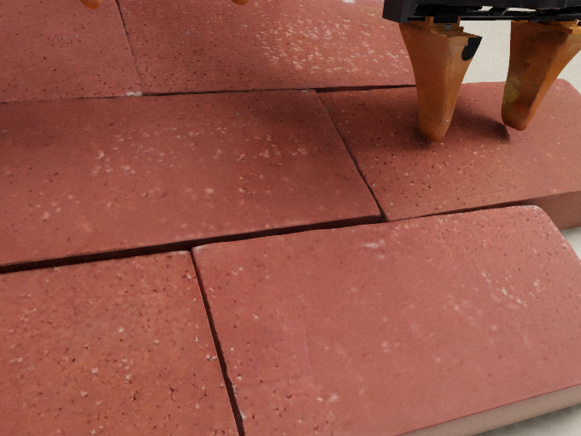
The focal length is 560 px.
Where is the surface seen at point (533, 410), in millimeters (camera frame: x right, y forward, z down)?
(136, 318, 108)

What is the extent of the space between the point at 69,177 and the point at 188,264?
86 mm

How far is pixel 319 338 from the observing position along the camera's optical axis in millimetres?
279

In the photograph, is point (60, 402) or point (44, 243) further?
point (44, 243)

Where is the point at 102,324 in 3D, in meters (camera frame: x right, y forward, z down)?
(-0.087, 0.258, 0.049)

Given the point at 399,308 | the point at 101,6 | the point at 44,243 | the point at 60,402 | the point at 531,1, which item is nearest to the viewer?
the point at 60,402

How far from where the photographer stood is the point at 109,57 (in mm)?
380

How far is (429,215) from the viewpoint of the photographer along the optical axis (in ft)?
1.15

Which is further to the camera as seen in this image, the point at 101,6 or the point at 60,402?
the point at 101,6

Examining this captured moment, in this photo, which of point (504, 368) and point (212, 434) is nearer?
point (212, 434)

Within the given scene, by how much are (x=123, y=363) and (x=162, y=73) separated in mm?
211

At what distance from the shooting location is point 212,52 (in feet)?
1.34

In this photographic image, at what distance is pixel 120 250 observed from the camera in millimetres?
287

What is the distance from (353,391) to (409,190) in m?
0.15

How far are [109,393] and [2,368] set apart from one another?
1.84 inches

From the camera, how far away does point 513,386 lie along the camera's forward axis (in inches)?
11.29

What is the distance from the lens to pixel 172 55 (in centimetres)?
39.6

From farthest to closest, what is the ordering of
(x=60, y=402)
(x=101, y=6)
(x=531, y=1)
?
(x=101, y=6)
(x=531, y=1)
(x=60, y=402)

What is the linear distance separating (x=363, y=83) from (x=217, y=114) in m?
0.12

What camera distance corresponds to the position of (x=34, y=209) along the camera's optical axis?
0.953ft

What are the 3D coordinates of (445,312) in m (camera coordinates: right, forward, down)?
(0.084, 0.307, 0.051)

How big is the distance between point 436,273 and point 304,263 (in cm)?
7.7

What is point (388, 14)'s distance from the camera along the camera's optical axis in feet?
1.13
